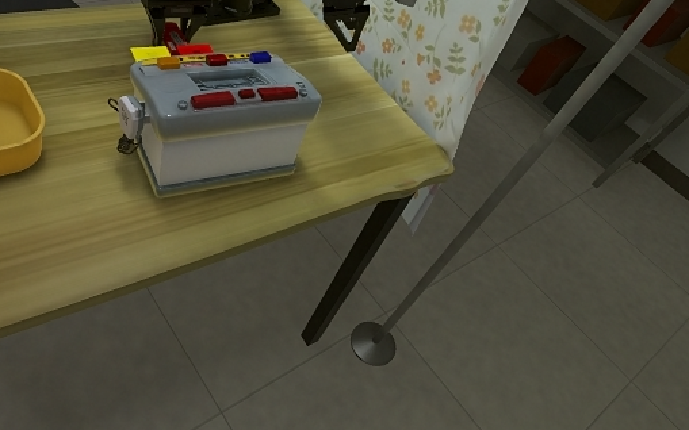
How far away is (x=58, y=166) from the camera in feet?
2.268

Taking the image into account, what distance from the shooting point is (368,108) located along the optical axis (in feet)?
3.318

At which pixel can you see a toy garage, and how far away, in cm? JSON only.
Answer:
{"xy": [221, 106], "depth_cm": 64.3}

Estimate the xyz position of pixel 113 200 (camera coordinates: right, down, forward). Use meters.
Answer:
(-0.319, -0.020, 0.686)

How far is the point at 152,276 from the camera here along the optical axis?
63.6cm

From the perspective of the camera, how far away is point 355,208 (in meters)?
0.853

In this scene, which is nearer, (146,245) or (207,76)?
(146,245)

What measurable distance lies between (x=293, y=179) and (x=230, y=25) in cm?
42.3

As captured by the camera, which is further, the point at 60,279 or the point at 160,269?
the point at 160,269

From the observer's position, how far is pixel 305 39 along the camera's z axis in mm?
1097

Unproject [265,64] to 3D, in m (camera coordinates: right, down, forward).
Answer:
(-0.116, -0.222, 0.761)

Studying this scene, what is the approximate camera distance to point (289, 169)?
2.678 feet

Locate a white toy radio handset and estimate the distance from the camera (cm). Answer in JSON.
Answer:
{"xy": [129, 106], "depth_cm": 62.5}

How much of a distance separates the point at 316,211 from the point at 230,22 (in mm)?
501

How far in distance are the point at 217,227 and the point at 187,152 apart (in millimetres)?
113

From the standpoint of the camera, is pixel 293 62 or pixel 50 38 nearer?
pixel 50 38

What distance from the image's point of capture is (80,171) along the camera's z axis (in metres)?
0.699

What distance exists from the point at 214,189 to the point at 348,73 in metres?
0.443

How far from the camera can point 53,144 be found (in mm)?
713
